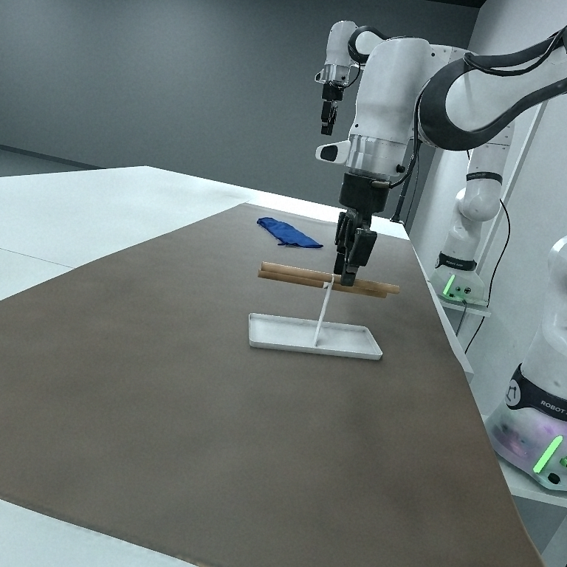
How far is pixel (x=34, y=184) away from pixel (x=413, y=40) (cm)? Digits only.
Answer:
143.5
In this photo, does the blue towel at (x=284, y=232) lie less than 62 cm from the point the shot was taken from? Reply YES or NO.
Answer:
NO
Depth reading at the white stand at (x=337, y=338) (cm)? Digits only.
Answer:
73.3
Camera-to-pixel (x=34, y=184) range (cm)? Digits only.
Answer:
142.9
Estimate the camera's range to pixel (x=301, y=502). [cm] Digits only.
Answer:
39.8
